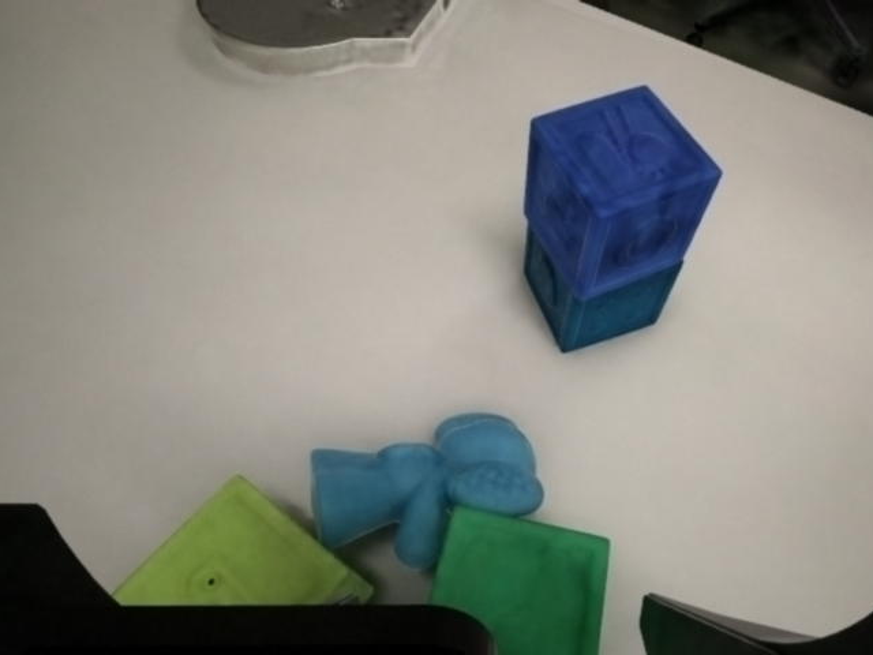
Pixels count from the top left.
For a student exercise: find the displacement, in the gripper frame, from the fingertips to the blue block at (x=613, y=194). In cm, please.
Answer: The fingertips need to go 4.0 centimeters right, 9.1 centimeters up and 9.2 centimeters forward.
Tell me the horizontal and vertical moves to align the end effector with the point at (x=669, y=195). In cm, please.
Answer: Move 6.0 centimeters right and 9.0 centimeters up.
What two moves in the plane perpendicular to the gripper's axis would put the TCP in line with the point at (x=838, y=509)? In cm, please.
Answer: The alignment correction needed for the point at (x=838, y=509) in the gripper's own frame is 14.9 centimeters right and 4.8 centimeters down.
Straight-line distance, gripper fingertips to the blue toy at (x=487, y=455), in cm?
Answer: About 7.3 centimeters straight-line.
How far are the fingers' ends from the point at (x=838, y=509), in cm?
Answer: The point at (x=838, y=509) is 18.0 centimeters away.
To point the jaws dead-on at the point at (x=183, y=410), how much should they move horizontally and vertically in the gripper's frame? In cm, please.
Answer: To line the gripper up with the point at (x=183, y=410) in its own frame, it should move 14.7 centimeters left and 1.1 centimeters down.
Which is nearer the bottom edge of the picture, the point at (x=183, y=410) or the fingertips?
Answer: The fingertips are closer to the bottom edge than the point at (x=183, y=410).
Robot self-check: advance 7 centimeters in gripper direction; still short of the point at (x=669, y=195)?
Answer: Yes
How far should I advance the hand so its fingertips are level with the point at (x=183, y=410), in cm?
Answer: 12.1 centimeters.
